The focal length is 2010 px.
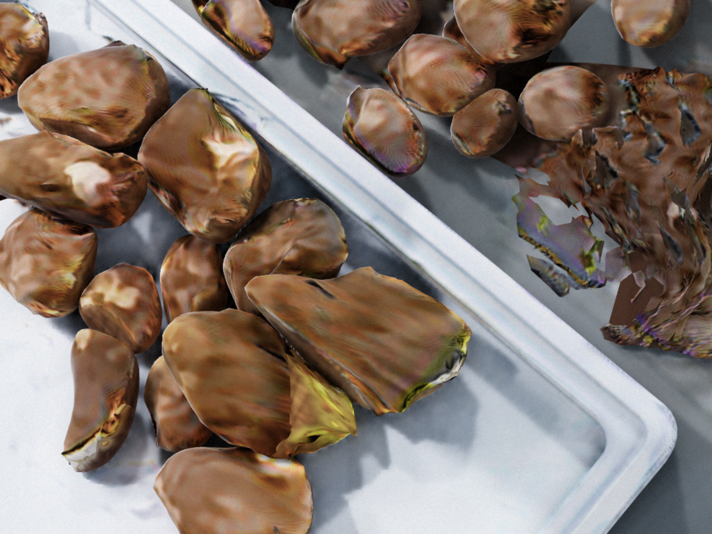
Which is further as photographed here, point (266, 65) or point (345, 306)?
point (266, 65)

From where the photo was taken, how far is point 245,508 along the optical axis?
951 mm

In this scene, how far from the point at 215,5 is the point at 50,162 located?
0.123 meters

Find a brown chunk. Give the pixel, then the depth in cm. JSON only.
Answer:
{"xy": [376, 349], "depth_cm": 96.0}

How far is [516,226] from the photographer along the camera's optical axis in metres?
1.015

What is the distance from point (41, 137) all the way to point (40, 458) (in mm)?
161

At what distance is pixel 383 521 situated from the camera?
3.205 ft

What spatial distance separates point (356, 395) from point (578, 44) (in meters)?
0.217

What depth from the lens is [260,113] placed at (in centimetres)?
100.6

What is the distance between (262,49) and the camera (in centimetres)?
102.0

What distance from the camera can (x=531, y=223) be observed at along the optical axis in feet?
3.315

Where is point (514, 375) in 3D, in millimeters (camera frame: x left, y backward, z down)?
(-77, -983, 53)

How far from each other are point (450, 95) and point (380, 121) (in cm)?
3.8

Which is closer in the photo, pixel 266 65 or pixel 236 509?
pixel 236 509

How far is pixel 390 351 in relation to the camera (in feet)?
3.151

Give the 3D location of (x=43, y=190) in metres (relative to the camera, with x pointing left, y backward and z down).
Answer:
(0.154, -0.993, -0.038)

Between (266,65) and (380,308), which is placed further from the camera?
(266,65)

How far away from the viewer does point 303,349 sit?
3.175 feet
